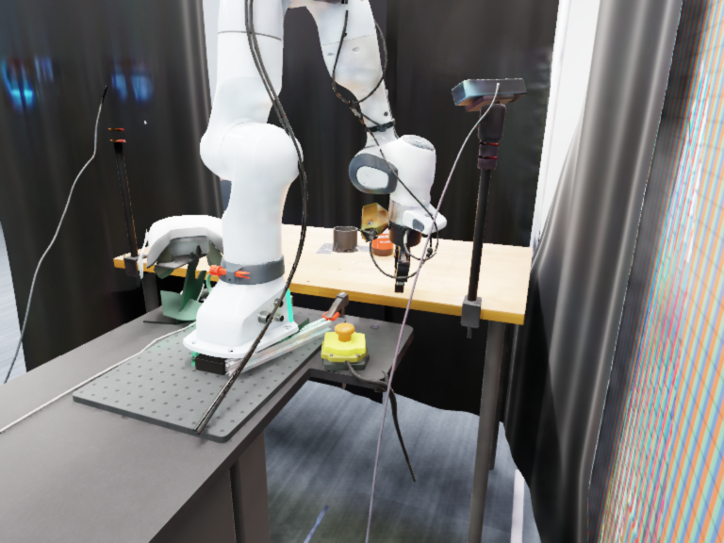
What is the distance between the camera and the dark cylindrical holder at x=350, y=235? About 1608 millimetres
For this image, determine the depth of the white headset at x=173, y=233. About 1078 millimetres
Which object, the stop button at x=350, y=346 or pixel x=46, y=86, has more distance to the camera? Pixel x=46, y=86
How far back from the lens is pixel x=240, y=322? About 881 millimetres
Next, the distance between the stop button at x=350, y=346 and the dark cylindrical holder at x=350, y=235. About 715 millimetres
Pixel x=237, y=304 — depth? About 896 millimetres
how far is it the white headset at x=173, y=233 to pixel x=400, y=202 About 488 millimetres
